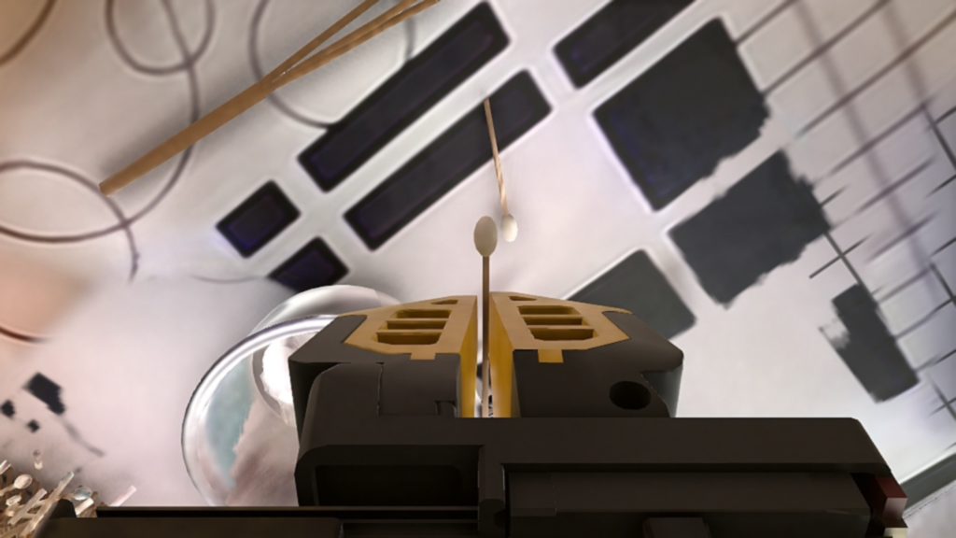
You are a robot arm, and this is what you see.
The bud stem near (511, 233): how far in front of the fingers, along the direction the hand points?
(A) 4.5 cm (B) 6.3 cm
(B) 6.3 cm
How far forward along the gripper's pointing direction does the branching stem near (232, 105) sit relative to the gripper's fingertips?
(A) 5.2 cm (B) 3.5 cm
(A) 5.2 cm
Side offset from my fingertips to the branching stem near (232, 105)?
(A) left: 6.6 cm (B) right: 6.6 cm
(A) left: 6.6 cm
